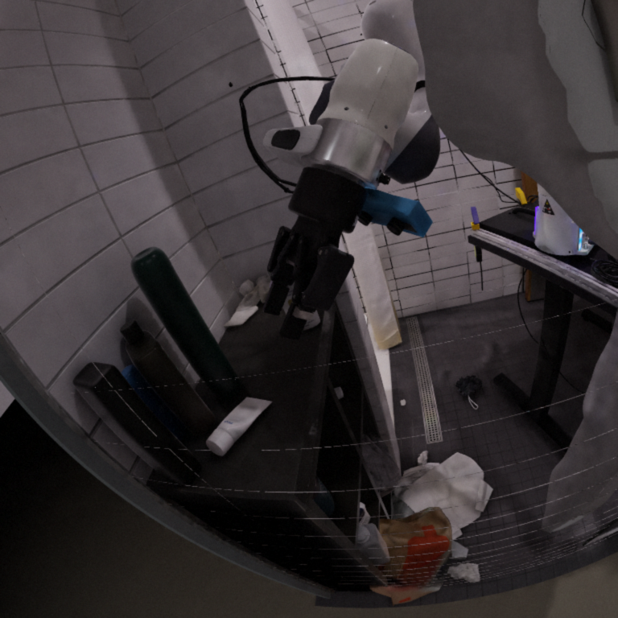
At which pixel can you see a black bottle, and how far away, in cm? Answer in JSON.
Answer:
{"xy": [162, 459], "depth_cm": 28.4}

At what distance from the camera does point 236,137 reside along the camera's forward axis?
1.640 ft

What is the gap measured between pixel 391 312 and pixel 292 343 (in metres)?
1.23

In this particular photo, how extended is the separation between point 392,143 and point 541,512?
1246 millimetres

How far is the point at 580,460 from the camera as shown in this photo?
301 millimetres

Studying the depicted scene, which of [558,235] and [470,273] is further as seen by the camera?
[470,273]

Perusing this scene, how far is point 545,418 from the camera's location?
3.181ft

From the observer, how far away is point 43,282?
0.26 m

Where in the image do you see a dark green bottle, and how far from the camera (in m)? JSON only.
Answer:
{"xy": [191, 344], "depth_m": 0.368}

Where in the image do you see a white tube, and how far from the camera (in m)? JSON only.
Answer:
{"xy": [252, 412], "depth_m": 0.374}

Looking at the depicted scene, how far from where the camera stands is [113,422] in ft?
0.86

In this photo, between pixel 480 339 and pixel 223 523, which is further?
pixel 480 339

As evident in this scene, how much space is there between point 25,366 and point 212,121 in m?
0.49

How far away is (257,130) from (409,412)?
129.3 centimetres

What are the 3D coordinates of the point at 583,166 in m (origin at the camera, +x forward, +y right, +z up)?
(0.083, 0.110, 0.057)

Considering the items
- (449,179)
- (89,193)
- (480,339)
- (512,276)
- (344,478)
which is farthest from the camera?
(512,276)

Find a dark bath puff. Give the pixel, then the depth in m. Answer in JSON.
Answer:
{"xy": [472, 385], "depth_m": 1.257}

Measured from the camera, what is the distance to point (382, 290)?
5.132 ft

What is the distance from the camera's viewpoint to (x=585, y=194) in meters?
0.09

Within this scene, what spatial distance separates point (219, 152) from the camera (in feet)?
1.70

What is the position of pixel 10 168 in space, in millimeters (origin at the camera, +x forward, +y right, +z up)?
(211, -328, 155)
